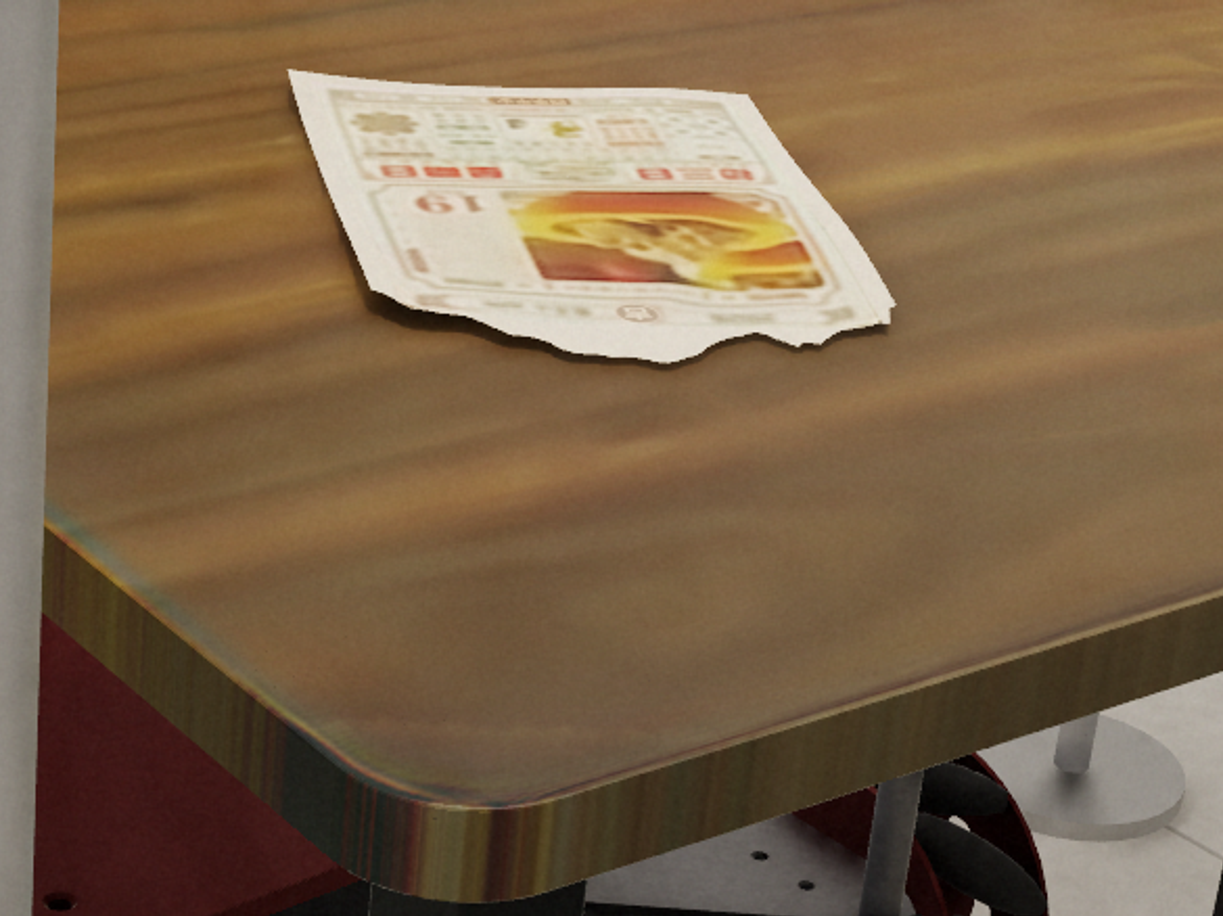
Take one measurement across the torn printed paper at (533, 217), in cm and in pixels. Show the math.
Actual span: about 12.6 cm
Opposite edges: (336, 208), (850, 234)
Span in pixels = sqrt((850 - 336)^2 + (234 - 208)^2) = 515 px
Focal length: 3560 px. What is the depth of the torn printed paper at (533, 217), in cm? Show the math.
Depth = focal length * actual span / span in pixels = 3560 * 12.6 / 515 = 87.1 cm
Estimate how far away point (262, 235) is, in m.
0.843
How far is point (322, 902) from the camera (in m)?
1.600
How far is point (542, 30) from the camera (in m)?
0.999
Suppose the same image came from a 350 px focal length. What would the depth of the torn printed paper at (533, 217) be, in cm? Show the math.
Depth = focal length * actual span / span in pixels = 350 * 12.6 / 515 = 8.6 cm
